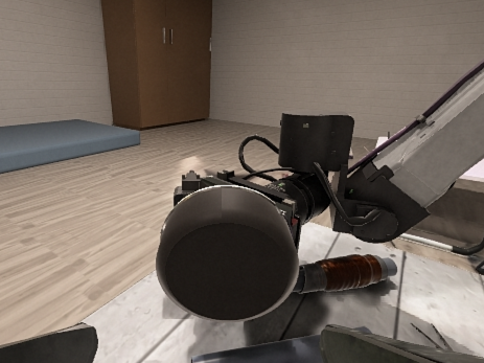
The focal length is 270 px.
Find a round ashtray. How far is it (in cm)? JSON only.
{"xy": [199, 255], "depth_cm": 14.8}
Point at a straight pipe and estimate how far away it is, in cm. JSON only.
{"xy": [361, 269], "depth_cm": 33.0}
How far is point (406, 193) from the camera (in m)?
0.257
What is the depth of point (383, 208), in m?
0.257
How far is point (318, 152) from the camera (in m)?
0.277
